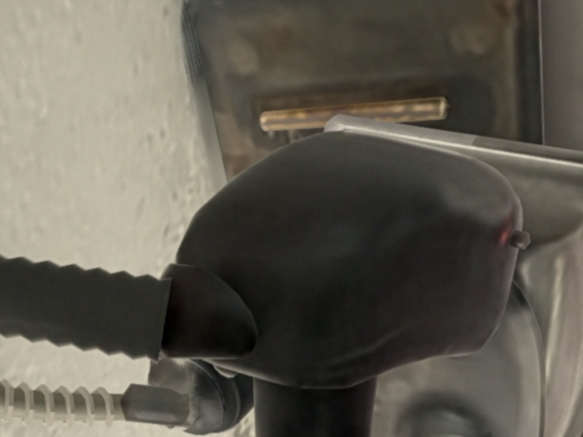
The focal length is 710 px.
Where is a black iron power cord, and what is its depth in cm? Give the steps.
Position in the image: (48, 314)
Edge pixels: (68, 345), (80, 267)
Apparent size = √((80 − 68)² + (345 − 267)²) = 79 px
Real size ≈ 1.5 cm
Depth = focal length × real size ÷ apparent size = 710 × 1.5 ÷ 79 = 13.5 cm
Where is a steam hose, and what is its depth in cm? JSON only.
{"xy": [35, 402], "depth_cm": 17.0}
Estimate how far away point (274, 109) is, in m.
0.327
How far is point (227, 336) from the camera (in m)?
0.138
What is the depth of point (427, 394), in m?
0.218
